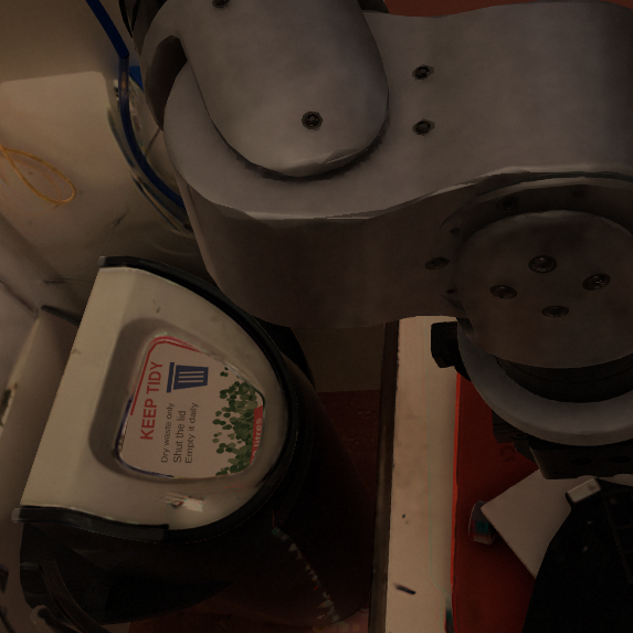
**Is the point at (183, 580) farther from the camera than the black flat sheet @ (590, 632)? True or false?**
True

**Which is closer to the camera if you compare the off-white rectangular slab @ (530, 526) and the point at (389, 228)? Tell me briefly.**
The closer one is the point at (389, 228).

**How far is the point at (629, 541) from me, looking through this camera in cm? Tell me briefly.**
Around 35.7 centimetres.

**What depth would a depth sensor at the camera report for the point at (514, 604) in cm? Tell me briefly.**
Roughly 38.4 centimetres from the viewpoint.

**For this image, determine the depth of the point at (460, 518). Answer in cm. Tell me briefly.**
40.9 centimetres or so.

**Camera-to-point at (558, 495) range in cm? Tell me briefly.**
37.9 centimetres or so.

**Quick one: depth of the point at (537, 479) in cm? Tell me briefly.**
The depth is 38.5 centimetres.

